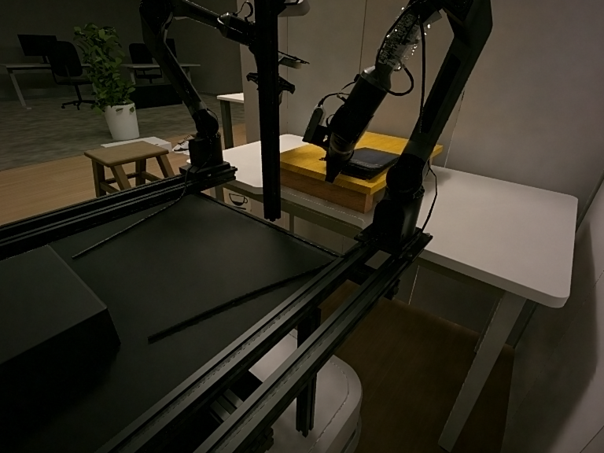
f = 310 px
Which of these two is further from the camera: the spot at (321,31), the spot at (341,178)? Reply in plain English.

Of the two, the spot at (321,31) and the spot at (341,178), the farther is the spot at (321,31).

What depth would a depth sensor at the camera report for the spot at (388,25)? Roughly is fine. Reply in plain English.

The distance between the lens and the spot at (388,25) is 112cm.

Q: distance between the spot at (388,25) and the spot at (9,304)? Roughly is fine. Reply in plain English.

The direct distance between the spot at (388,25) and the spot at (9,304) works out to 128cm.

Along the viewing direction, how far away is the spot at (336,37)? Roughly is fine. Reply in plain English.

Looking through the camera, the spot at (336,37) is about 125cm away.

